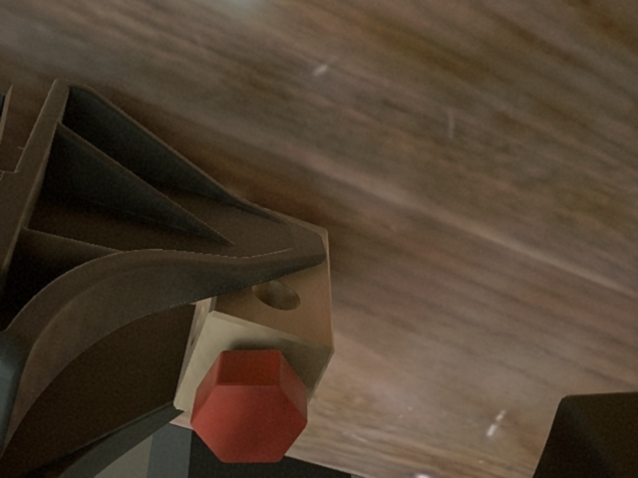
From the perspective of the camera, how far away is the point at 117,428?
0.169 m

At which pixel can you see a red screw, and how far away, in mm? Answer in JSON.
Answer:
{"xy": [237, 385], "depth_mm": 154}

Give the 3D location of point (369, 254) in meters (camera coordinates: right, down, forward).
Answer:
(0.016, 0.005, 0.232)

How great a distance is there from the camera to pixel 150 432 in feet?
0.594

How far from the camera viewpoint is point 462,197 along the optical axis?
225mm

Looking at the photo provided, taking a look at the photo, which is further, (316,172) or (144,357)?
(316,172)

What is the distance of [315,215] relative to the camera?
224 mm

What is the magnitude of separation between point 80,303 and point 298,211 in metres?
0.109

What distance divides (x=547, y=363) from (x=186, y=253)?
0.156 m

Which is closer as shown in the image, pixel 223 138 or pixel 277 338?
pixel 277 338

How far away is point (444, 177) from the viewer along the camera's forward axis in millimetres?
221

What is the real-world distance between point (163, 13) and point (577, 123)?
119 mm

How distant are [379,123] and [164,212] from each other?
0.070 meters

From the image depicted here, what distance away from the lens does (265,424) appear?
0.158 metres

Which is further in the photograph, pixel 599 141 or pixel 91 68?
pixel 599 141

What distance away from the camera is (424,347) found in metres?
0.253

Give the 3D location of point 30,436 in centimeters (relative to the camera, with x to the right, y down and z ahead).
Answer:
(-6.1, 4.2, 15.9)

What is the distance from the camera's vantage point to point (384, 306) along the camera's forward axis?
0.243 meters
